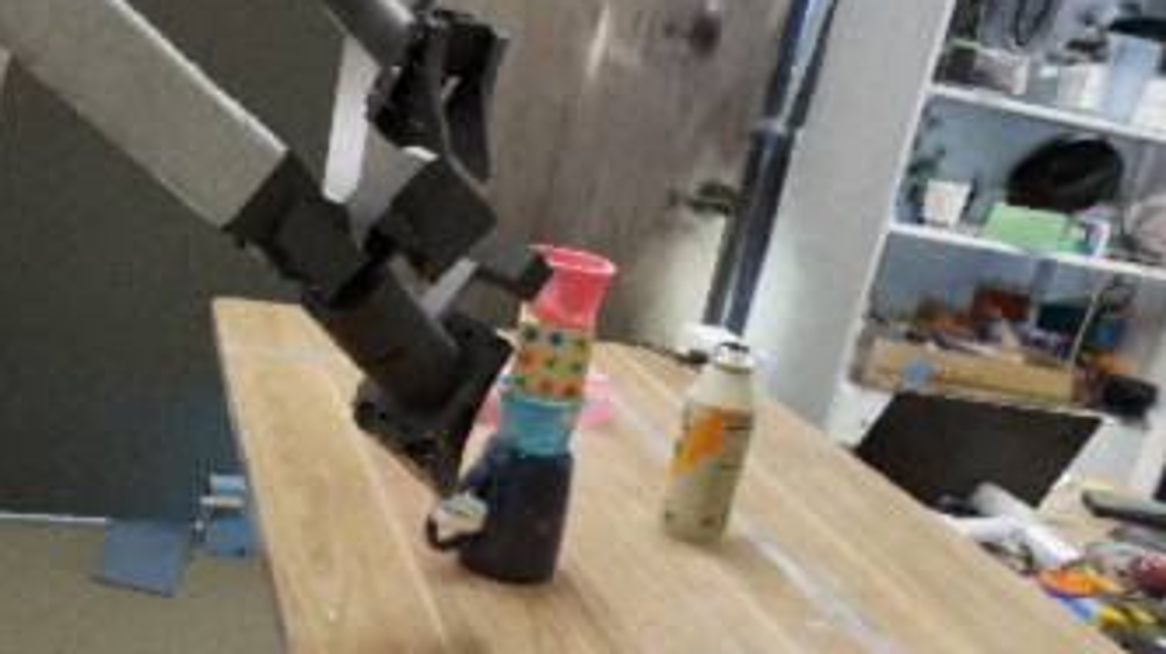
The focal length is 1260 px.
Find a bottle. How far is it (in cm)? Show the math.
Pixel: (723, 424)
Edges: (687, 545), (737, 343)
Size in the image = sqrt((737 - 687)^2 + (545 - 343)^2) = 208 px
True size ≈ 18.7 cm
Depth = focal length * true size / size in the image = 1260 * 18.7 / 208 = 113.3 cm
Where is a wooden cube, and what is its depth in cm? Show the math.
Pixel: (558, 358)
Edges: (543, 398), (558, 325)
Size in the image = sqrt((558 - 543)^2 + (398 - 325)^2) = 75 px
True size ≈ 5.7 cm
Depth = focal length * true size / size in the image = 1260 * 5.7 / 75 = 95.8 cm
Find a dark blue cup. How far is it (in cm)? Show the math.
Pixel: (537, 491)
Edges: (484, 580), (510, 448)
Size in the image = sqrt((510 - 484)^2 + (580 - 448)^2) = 135 px
True size ≈ 10.8 cm
Depth = focal length * true size / size in the image = 1260 * 10.8 / 135 = 100.8 cm
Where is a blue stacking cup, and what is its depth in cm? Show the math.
Pixel: (537, 428)
Edges: (497, 410), (573, 426)
Size in the image = sqrt((573 - 497)^2 + (426 - 410)^2) = 78 px
True size ≈ 5.9 cm
Depth = focal length * true size / size in the image = 1260 * 5.9 / 78 = 95.3 cm
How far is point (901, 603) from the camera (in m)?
1.108
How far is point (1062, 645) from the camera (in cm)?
108.8
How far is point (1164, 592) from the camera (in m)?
1.423
